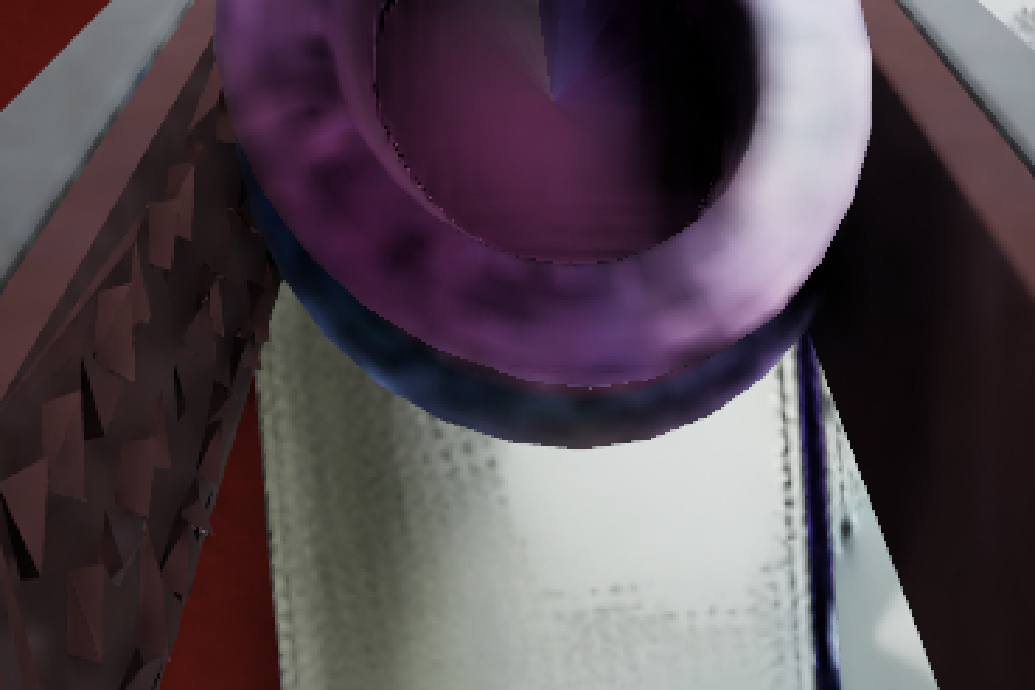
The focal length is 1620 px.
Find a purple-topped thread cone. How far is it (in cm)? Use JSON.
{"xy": [570, 124], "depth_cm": 6.9}
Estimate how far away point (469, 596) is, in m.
0.31
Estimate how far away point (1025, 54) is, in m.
0.07
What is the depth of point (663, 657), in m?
0.31
